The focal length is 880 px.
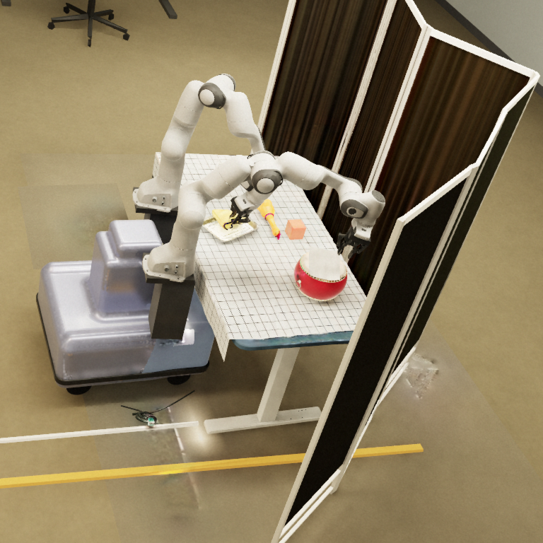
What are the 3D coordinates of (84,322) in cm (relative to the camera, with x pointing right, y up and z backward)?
(-83.1, -22.8, -392.2)

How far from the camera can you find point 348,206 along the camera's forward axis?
3.566m

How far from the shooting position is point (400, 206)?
4369 millimetres

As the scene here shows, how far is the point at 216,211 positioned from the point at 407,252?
1.483 meters

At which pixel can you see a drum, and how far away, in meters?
[331,290], 3.791 meters

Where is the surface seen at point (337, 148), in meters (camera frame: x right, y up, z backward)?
(0.364, 0.680, -4.864)

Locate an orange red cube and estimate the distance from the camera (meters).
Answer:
[293, 233], 4.148 meters

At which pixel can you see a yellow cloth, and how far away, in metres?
(225, 222), 4.063 metres

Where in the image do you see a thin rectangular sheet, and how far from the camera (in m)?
(321, 267), 3.815 m

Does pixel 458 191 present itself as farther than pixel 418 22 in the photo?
No

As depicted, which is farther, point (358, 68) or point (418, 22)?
point (358, 68)

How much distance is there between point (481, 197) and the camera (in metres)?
4.034

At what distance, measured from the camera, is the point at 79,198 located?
5289 mm

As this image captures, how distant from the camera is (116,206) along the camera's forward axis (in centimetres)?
530.9

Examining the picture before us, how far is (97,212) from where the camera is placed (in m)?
5.221

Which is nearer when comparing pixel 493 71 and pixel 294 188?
pixel 493 71

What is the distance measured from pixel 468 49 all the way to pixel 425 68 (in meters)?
0.216

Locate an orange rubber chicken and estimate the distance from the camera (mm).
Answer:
(266,206), 4241 mm

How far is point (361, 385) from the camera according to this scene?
331.3 centimetres

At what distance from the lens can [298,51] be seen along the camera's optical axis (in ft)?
15.172

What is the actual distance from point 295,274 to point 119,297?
799mm

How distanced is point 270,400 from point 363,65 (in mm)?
1796
